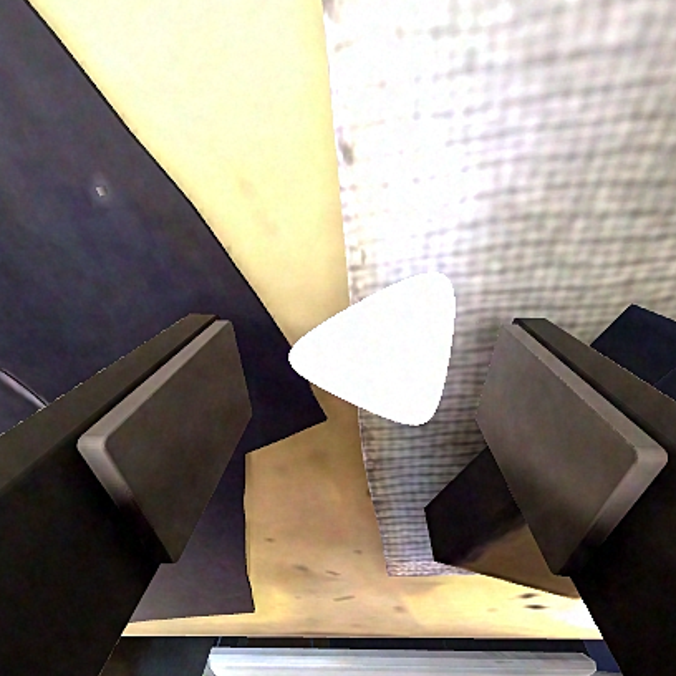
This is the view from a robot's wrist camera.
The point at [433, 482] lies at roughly 10 cm from the camera.
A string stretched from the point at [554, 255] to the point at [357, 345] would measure 5 cm.
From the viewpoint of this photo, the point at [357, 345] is 8 cm away.
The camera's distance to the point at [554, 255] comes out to 7 cm.
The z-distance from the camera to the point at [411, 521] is 11 cm.
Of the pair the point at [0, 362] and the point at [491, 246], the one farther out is the point at [0, 362].
